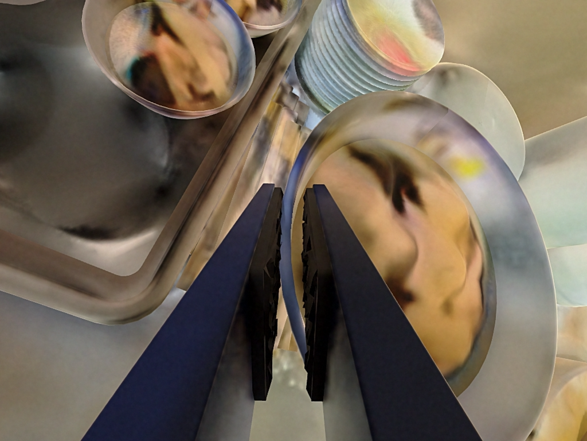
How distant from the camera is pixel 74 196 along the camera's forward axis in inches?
9.02

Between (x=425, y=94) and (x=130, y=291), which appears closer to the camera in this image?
(x=130, y=291)

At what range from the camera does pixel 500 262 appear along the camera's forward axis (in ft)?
0.459

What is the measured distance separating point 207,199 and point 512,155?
34.2 centimetres

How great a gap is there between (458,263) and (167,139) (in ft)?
0.841

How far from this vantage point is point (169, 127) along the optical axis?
0.886 feet

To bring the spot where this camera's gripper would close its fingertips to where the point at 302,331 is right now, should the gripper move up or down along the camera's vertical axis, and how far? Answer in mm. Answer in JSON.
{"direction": "down", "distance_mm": 26}

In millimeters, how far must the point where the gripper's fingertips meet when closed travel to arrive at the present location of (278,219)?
27

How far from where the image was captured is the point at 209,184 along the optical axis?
0.220 metres

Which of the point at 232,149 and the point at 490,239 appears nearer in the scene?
the point at 490,239

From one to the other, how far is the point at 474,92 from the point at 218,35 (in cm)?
28.6

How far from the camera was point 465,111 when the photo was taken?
0.315m

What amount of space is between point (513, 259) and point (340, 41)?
223 millimetres

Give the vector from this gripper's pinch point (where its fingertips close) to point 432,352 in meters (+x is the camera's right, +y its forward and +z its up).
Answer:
(0.052, 0.016, -0.048)

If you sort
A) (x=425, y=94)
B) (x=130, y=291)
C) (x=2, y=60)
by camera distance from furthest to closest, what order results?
1. (x=425, y=94)
2. (x=2, y=60)
3. (x=130, y=291)

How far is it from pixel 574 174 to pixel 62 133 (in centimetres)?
49.6

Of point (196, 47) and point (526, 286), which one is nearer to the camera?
point (526, 286)

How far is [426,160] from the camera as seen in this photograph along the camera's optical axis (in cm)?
13.8

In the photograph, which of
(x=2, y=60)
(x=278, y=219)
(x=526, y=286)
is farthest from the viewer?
(x=2, y=60)

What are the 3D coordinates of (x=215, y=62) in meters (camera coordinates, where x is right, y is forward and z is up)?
(-0.068, 0.250, 0.137)

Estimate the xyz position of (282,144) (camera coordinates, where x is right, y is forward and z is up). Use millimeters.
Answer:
(-12, 295, 78)

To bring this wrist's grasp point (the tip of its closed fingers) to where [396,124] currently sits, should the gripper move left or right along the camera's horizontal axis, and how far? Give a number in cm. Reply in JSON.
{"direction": "right", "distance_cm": 4.5}

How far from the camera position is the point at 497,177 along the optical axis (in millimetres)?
136

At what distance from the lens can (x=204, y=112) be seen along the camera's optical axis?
0.736 ft

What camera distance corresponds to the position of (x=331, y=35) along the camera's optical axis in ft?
0.858

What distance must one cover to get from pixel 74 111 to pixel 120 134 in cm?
3.7

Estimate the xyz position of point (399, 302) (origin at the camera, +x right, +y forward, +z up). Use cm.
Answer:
(3.9, 10.6, -3.0)
